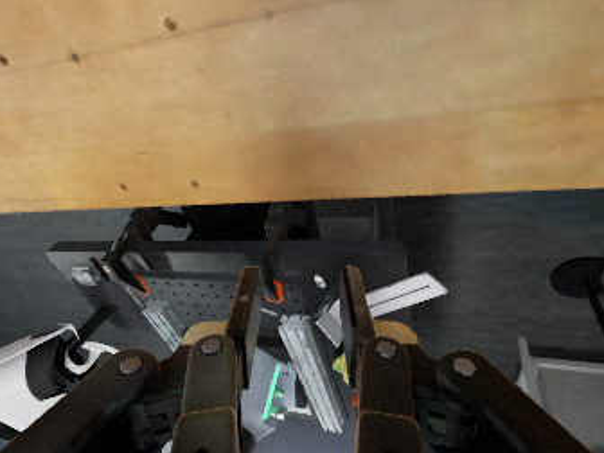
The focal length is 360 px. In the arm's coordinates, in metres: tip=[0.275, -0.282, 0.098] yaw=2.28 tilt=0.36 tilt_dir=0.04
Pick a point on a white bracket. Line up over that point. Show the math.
White bracket: pixel (378, 299)
Going straight down, the gripper lands at: (350, 116)
Gap right in the image ~ 0.052 m
Gap up in the image ~ -0.283 m
Image right, in the arm's axes = (cos(yaw), sin(yaw)) = (cos(2.28), sin(2.28)) = (-0.651, 0.759)
Image up, in the arm's axes = (-sin(yaw), cos(yaw)) = (-0.759, -0.651)
Move = gap right * image right + gap up * image up = 0.052 * (-0.651, 0.759) + (-0.283) * (-0.759, -0.651) = (0.181, 0.224) m
New position = tip + move = (0.275, -0.282) + (0.181, 0.224) = (0.456, -0.058) m
Length of the move = sqrt(0.181**2 + 0.224**2) = 0.288 m
Already lined up (within 0.02 m)? 0.288 >= 0.02, so no
